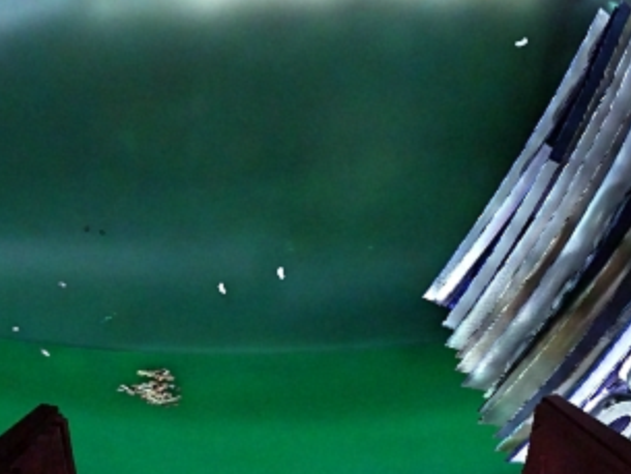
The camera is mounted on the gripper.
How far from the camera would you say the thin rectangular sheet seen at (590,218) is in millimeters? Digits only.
212
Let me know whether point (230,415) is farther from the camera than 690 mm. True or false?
false
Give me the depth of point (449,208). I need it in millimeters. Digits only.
290
